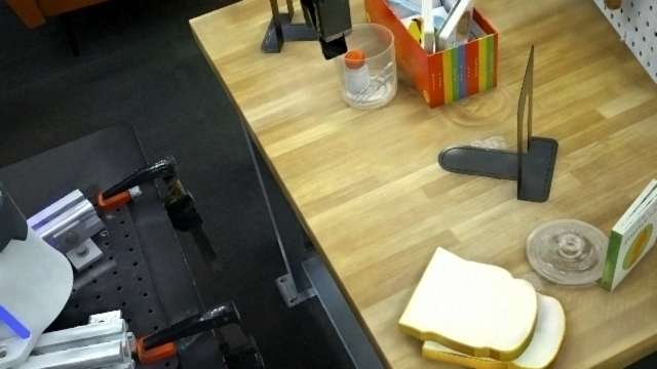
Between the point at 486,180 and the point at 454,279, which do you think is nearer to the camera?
the point at 454,279

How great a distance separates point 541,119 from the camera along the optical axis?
99.4 cm

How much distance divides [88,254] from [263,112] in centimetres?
35.2

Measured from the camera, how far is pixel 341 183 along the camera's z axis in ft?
3.17

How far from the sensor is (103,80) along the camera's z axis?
249.2 cm

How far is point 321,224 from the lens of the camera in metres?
0.92

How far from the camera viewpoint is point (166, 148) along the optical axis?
2189 mm

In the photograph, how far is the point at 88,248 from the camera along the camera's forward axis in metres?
0.88

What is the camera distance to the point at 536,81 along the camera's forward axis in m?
1.05

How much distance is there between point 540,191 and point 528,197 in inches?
0.73

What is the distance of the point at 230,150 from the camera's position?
213.8 centimetres

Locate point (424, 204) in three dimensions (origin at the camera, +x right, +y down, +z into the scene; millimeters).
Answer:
(122, 25, 918)

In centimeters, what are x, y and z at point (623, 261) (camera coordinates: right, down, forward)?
(31.3, 8.2, 76.7)

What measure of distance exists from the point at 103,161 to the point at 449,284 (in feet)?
1.73

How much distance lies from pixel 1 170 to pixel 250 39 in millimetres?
454

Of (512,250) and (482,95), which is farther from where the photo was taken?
(482,95)

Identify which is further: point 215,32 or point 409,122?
point 215,32
